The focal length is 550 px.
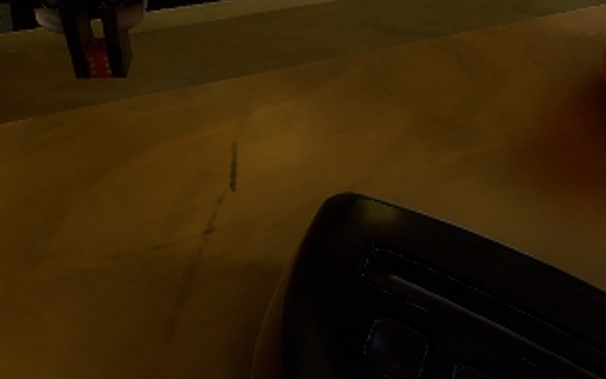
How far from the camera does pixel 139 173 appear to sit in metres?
0.18

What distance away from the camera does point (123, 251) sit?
0.16 metres

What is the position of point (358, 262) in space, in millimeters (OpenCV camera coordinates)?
(10, 14, 125)

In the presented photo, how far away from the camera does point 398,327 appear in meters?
0.12

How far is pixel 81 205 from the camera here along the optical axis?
6.44 inches

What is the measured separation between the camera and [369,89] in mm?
231

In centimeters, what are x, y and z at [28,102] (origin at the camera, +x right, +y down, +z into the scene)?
(-16.3, -5.0, 29.8)

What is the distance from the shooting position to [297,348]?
0.376ft

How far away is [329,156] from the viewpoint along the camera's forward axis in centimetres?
20.1

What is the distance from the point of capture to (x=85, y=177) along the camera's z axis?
171mm

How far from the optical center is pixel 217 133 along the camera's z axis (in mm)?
197

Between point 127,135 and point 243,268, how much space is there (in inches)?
2.51

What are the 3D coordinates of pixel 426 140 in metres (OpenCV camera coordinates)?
(0.043, -0.020, 0.218)
